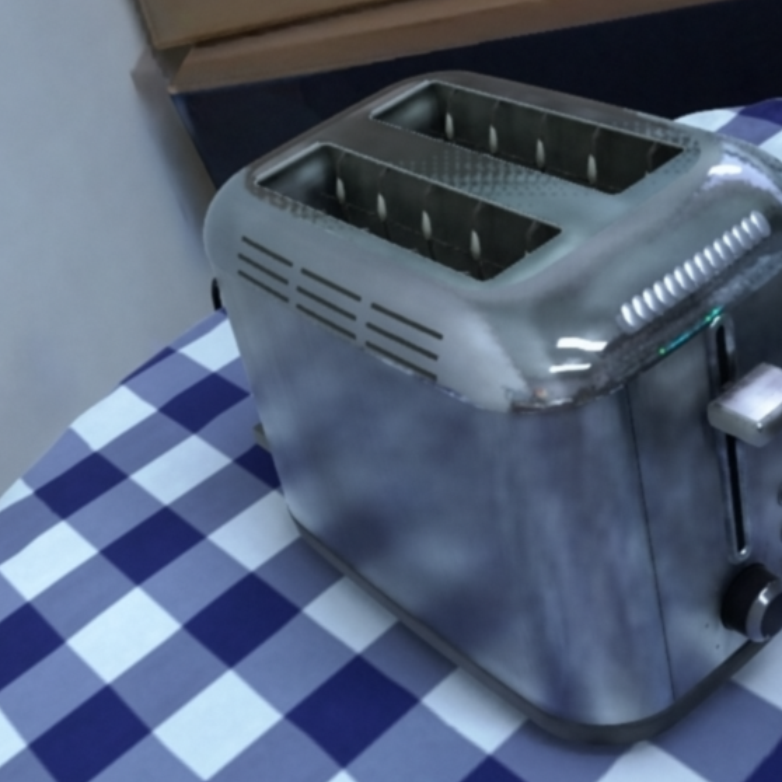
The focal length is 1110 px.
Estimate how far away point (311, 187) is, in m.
0.450
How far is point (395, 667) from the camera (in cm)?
48.1
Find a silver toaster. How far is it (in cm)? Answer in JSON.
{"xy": [586, 307], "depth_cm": 32.4}
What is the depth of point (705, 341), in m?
0.337
